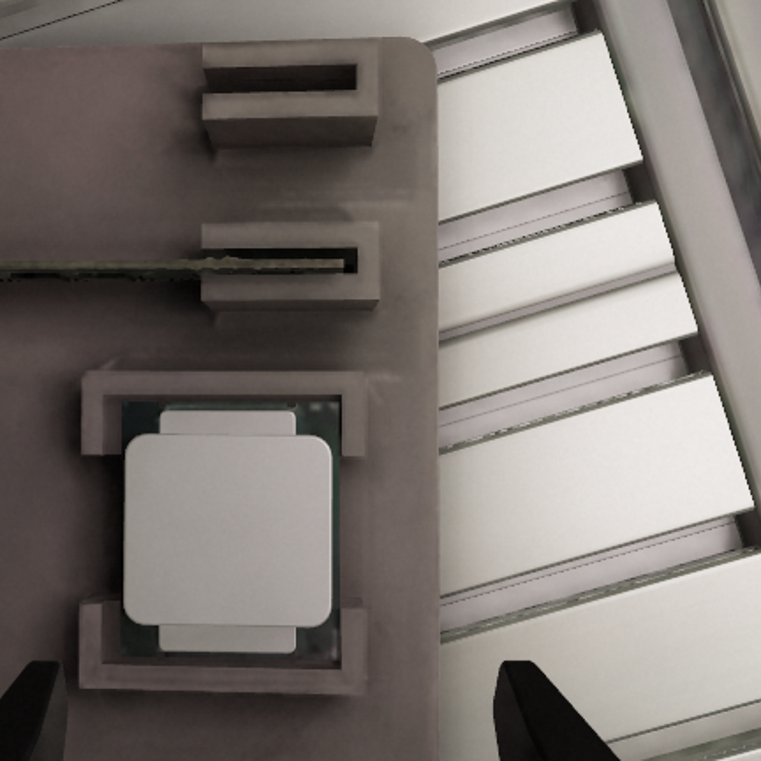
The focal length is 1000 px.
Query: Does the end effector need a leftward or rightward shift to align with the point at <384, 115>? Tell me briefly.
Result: I'd say right.
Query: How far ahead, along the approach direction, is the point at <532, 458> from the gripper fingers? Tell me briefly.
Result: Approximately 3.4 inches.
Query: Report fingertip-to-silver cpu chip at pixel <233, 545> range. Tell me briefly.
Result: I estimate 2.7 inches.
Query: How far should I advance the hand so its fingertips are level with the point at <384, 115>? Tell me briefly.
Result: Looks like 4.8 inches.
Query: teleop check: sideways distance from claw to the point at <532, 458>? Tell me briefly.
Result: Roughly 2.3 inches right for the point at <532, 458>.
